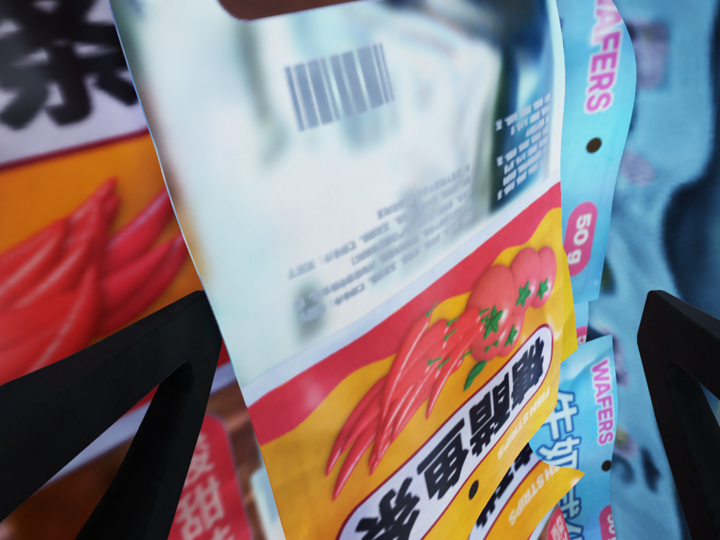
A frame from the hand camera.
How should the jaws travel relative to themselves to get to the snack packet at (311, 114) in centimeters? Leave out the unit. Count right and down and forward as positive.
-2.4, -3.8, 1.8
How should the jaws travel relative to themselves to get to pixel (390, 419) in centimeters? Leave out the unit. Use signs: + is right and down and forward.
-1.1, 5.1, 1.4
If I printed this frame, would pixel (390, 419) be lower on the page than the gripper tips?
yes
